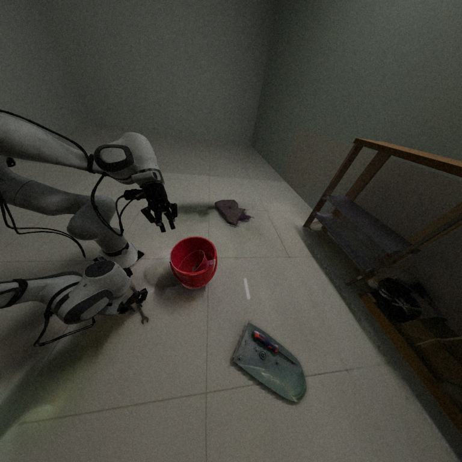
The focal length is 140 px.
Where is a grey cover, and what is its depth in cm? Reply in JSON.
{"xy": [277, 377], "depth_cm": 56.1}
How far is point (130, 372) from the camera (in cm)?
52.9
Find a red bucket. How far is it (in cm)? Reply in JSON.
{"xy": [207, 246], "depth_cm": 80.5}
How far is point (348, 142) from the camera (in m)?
1.20
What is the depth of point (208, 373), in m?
0.55
